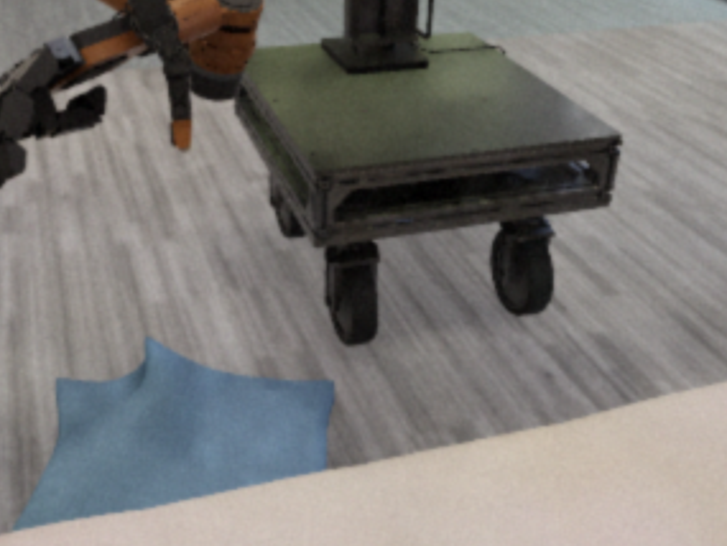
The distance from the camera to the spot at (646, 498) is 78.4 centimeters.
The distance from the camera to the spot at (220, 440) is 118.6 centimeters.
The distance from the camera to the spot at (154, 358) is 123.2 centimeters.
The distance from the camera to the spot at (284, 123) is 150.4 centimeters.
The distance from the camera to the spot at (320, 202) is 138.3 centimeters.
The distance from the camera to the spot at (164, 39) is 89.4 centimeters.
